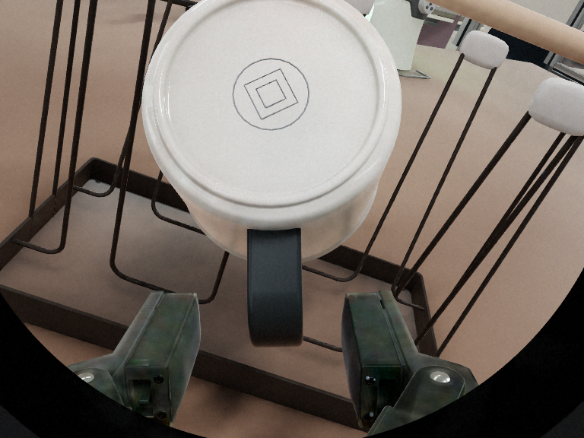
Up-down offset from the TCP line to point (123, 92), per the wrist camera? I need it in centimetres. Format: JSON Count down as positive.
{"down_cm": -6.1}
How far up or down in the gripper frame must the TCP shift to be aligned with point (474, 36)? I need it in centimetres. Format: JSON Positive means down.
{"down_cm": -9.8}
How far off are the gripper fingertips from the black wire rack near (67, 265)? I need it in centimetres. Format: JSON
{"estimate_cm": 13.4}
